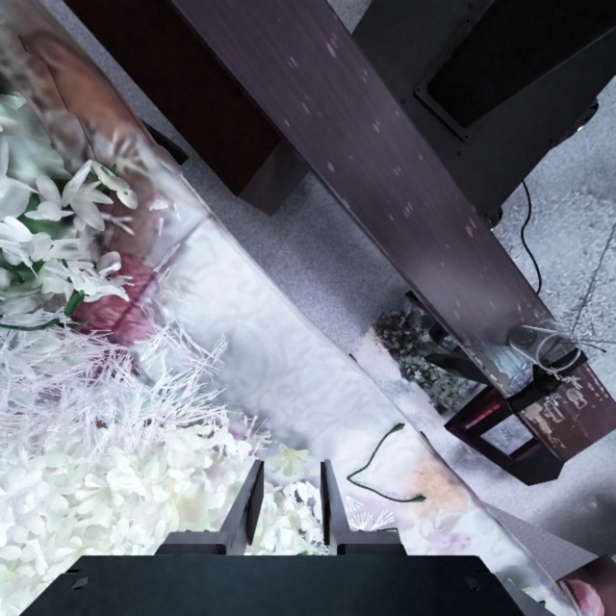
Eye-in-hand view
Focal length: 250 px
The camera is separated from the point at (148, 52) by 39.4 centimetres.
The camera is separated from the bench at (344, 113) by 38.2 centimetres.
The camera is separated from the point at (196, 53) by 39.5 centimetres.
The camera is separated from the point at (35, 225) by 13.4 centimetres.
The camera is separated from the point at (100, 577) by 8.6 centimetres.
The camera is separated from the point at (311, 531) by 20.1 centimetres.
